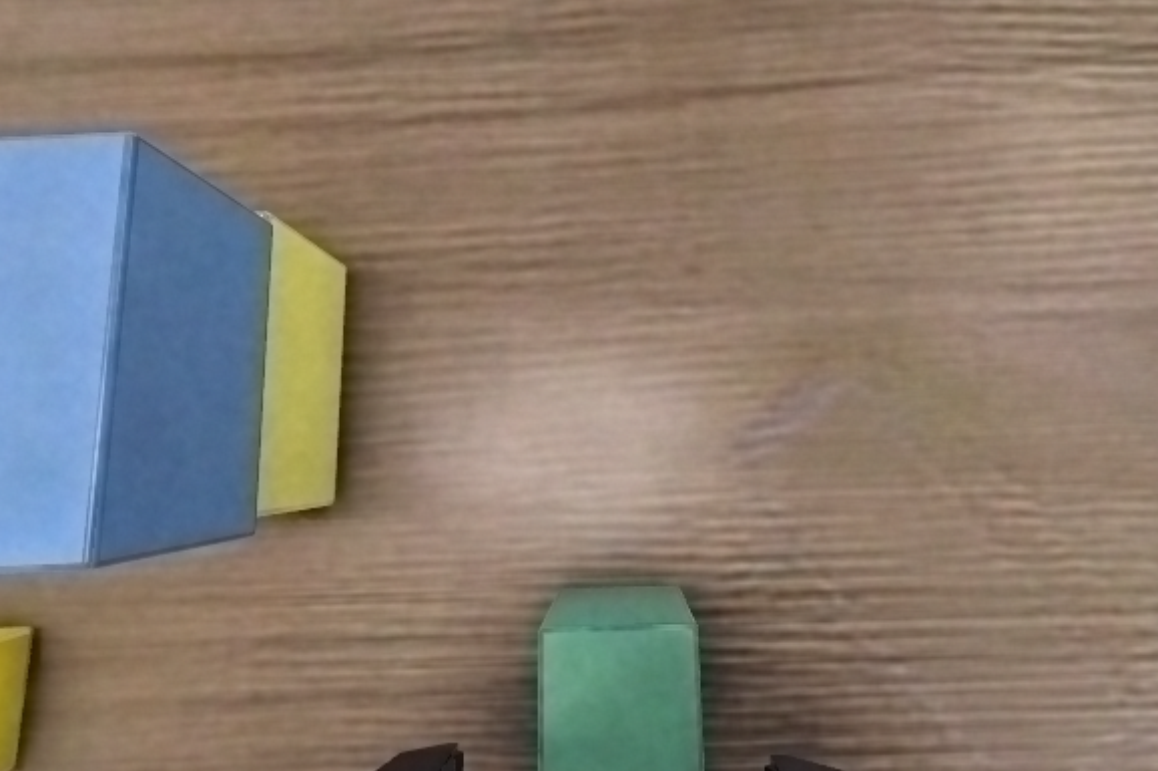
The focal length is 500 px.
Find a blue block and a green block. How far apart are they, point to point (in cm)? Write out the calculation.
Blue block: at (53, 322), depth ≈ 6.6 cm
Green block: at (599, 757), depth ≈ 8.5 cm
Gap in the image plane ≈ 10.2 cm
Depth gap = 8.5 - 6.6 = 1.9 cm
Distance = √(gap in the image plane² + depth gap²) = √(10.2² + 1.9²) = 10.4 cm
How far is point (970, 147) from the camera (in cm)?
13.0
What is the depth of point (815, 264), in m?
0.127
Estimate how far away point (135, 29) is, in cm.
13.7
